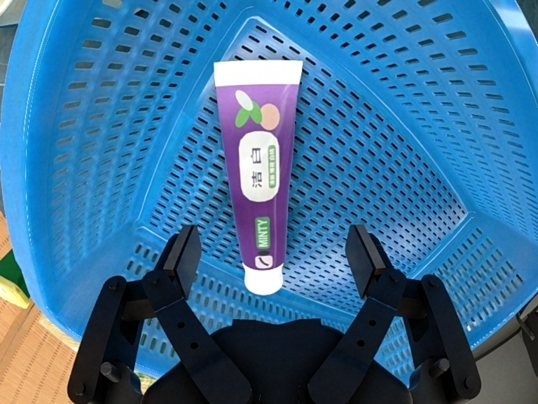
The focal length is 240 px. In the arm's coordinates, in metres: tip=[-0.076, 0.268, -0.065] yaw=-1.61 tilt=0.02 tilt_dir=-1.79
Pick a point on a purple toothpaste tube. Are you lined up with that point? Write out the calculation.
Purple toothpaste tube: pixel (256, 170)
Spot straight below the gripper: (272, 215)
Error right in the image ~ -0.010 m
Error up in the image ~ 0.032 m
Image right, in the arm's axes = (cos(yaw), sin(yaw)) = (cos(-1.61), sin(-1.61)) = (-0.039, -0.999)
Image up, in the arm's axes = (-sin(yaw), cos(yaw)) = (0.999, -0.039)
Move = error right * image right + error up * image up = -0.010 * (-0.039, -0.999) + 0.032 * (0.999, -0.039) = (0.032, 0.009) m
New position = tip + move = (-0.076, 0.268) + (0.032, 0.009) = (-0.044, 0.277) m
Length of the move = sqrt(0.032**2 + 0.009**2) = 0.033 m
Lined up (within 0.02 m)? 0.033 >= 0.02, so no
